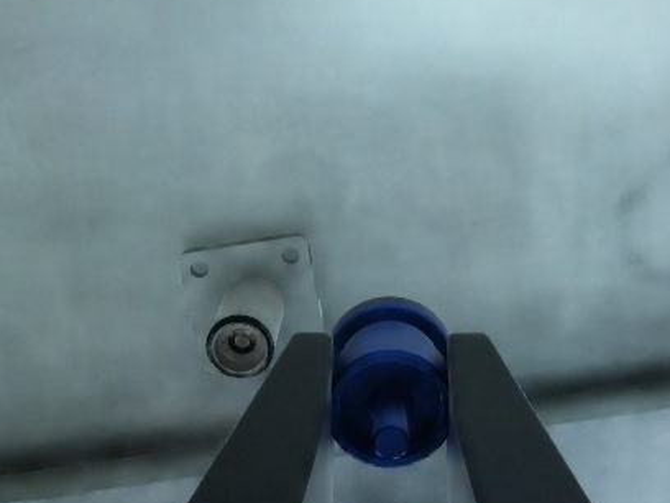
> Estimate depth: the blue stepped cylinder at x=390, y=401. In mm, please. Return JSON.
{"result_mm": 117}
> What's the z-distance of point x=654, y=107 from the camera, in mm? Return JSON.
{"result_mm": 149}
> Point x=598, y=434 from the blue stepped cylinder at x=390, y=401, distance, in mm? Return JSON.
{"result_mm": 48}
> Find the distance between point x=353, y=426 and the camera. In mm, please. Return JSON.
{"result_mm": 121}
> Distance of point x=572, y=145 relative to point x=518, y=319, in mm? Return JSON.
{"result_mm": 25}
